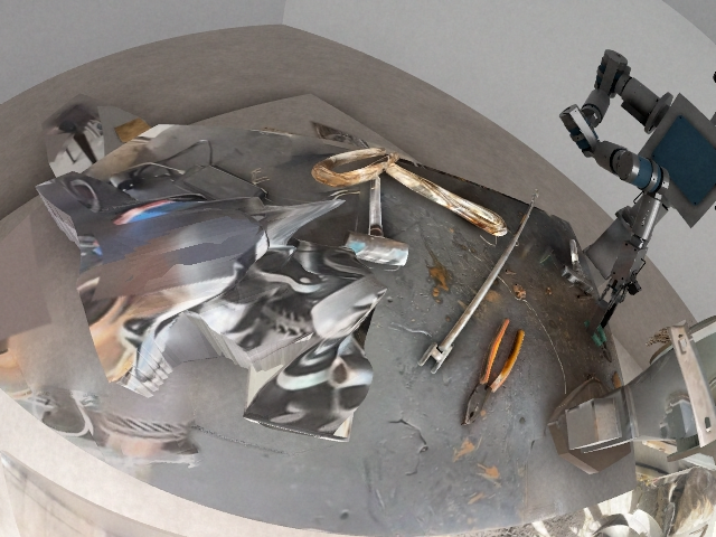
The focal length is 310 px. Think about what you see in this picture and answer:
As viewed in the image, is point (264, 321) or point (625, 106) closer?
point (264, 321)

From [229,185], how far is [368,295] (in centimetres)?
39.9

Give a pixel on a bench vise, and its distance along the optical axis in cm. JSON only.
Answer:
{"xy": [592, 420], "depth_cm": 32.1}

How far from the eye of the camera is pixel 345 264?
0.386 m

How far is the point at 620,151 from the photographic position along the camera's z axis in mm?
460

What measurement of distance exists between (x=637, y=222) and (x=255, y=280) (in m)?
0.681

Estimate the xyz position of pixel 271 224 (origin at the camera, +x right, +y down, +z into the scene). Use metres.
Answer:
(-0.091, -0.047, 0.315)

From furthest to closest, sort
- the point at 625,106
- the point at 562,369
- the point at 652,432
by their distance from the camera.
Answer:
1. the point at 625,106
2. the point at 562,369
3. the point at 652,432

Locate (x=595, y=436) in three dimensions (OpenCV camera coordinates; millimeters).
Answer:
(340, 241, 303)

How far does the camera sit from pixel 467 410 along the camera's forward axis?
40.7 centimetres

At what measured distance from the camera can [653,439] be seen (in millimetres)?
267

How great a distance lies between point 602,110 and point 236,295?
101.2 cm

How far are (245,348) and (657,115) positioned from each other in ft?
3.743

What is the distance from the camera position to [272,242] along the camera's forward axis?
1.131ft

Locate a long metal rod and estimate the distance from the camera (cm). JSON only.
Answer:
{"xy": [469, 312], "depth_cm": 50.9}

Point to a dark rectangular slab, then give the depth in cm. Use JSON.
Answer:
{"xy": [208, 180], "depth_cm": 56.6}

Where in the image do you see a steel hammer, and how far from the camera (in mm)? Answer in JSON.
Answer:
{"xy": [397, 251], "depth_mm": 519}

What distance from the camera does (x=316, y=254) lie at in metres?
0.398

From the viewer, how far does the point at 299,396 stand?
1.109 ft

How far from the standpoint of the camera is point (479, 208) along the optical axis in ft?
2.200

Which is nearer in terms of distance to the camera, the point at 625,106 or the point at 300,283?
the point at 300,283

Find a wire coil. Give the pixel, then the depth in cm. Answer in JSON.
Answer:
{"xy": [333, 161], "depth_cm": 63.0}
